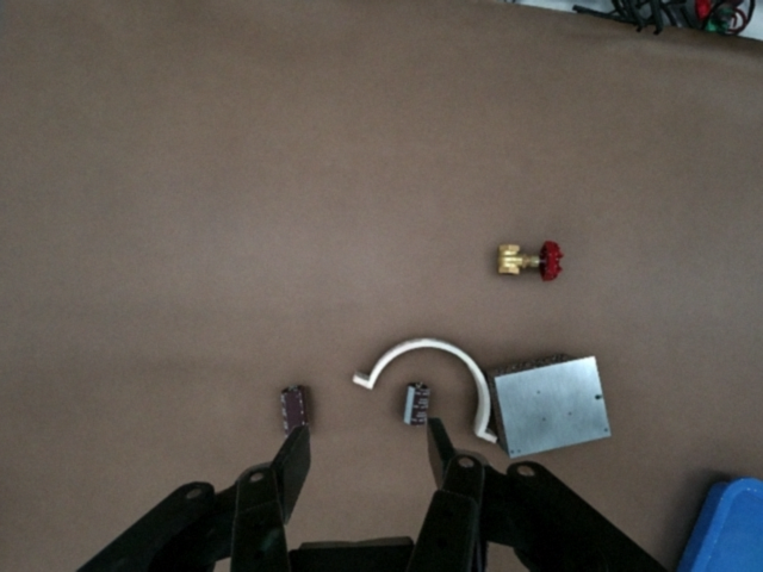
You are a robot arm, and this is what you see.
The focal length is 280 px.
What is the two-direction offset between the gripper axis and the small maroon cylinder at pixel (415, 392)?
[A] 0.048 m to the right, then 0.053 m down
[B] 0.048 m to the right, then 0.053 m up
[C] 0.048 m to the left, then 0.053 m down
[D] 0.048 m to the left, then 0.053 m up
A
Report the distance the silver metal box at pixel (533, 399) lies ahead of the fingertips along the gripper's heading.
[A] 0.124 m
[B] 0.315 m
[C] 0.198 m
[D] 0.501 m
C
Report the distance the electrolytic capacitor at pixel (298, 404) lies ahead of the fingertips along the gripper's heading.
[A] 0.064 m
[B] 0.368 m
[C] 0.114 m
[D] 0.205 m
D
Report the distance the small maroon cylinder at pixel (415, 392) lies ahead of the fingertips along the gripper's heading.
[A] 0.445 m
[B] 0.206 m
B
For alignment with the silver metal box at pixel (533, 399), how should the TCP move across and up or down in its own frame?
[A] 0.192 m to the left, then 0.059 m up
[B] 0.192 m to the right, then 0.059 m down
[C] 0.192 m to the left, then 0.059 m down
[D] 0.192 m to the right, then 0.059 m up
B
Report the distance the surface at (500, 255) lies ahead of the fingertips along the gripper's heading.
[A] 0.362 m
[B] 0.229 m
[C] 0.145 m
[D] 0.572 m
B
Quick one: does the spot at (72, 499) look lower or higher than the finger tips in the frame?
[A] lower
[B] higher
A
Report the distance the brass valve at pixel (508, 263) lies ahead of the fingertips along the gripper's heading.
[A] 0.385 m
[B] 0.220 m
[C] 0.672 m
B
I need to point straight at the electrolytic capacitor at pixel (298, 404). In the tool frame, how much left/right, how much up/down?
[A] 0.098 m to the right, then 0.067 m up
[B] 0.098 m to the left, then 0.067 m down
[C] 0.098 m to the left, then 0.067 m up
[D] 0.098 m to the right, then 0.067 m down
B
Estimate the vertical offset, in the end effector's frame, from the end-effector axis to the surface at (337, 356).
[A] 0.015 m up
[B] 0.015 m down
B
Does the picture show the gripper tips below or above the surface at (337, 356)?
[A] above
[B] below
B
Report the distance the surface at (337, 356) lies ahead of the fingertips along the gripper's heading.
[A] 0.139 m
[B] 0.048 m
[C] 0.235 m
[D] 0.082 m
C
